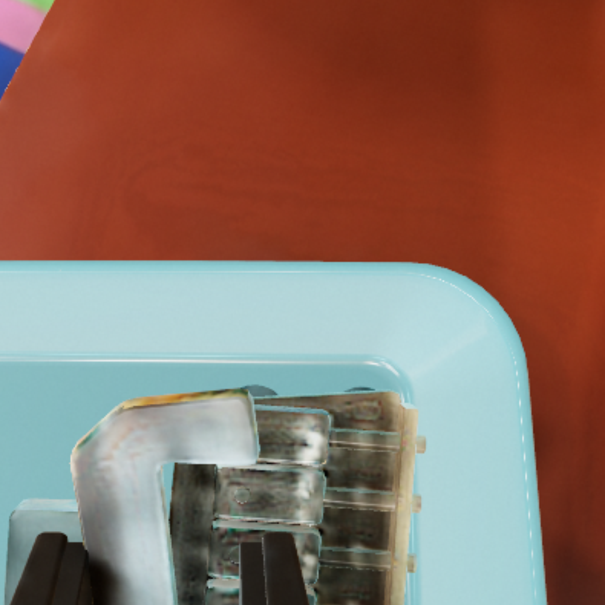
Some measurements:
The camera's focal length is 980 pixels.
Which is the far one, the grey l-shaped bar seen at (100, 470) or point (255, 184)?
Probably point (255, 184).
Give me the depth of point (235, 118).
213 mm, roughly.
Please report the distance between the lens and point (475, 213).
The camera is 214 mm from point (475, 213).
how much further is point (192, 218) than point (71, 601) from the cam
It's 88 mm deeper.
How far into the scene is point (599, 250), counting from the camera?
Depth: 215 mm.
How far is point (71, 601) to the grey l-shaped bar seen at (100, 470)?
About 15 mm.
please estimate depth for point (576, 230)
It's roughly 215 mm from the lens.
